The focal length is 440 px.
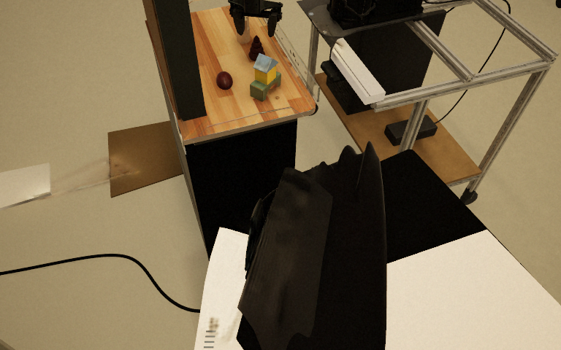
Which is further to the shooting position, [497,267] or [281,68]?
[281,68]

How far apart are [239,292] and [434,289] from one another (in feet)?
0.931

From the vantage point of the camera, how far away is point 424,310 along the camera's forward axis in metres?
0.621

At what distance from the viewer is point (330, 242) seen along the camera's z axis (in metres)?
0.656

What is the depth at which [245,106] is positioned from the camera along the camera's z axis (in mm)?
813

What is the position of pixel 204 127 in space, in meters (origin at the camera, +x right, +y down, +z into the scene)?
(-0.133, -0.084, 0.776)

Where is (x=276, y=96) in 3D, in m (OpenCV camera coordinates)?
(-0.008, -0.148, 0.831)

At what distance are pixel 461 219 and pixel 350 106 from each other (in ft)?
2.127

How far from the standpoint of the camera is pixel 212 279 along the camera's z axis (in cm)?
64.4

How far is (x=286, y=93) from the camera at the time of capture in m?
0.837

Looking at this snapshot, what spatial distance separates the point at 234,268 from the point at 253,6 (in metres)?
0.456

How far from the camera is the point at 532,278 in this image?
0.656 metres

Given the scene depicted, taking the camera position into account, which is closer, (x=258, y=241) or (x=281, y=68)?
(x=258, y=241)

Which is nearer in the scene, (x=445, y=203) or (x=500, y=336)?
(x=500, y=336)

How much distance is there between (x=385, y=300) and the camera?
0.623m

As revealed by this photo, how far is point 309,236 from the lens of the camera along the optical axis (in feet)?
2.125

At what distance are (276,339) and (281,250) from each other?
0.124 meters
